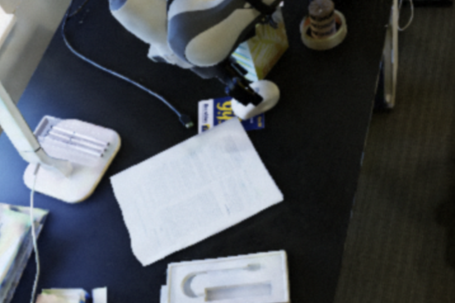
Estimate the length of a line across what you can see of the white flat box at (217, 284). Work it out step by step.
Real span ≈ 22.4 cm
Endpoints: (161, 290), (288, 278)
Span in pixels = √((288 - 161)² + (290 - 278)²) = 128 px
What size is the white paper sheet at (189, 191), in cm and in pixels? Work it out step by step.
Real span ≈ 27.8 cm
Endpoints: (126, 223), (259, 158)
Span in pixels = √((259 - 126)² + (223 - 158)²) = 148 px
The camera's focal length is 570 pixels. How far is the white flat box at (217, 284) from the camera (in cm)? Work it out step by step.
Distance from the camera = focal length × real span / span in pixels = 570 × 22.4 / 128 = 99.8 cm
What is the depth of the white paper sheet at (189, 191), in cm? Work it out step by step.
Distance from the camera = focal length × real span / span in pixels = 570 × 27.8 / 148 = 107.1 cm
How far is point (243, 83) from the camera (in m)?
1.027
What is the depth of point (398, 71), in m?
1.998
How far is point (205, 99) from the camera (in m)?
1.181
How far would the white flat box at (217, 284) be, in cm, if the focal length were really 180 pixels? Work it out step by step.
Distance from the camera = focal length × real span / span in pixels = 180 × 22.4 / 128 = 31.5 cm
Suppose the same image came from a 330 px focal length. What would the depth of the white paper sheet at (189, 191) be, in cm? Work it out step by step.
Distance from the camera = focal length × real span / span in pixels = 330 × 27.8 / 148 = 62.0 cm
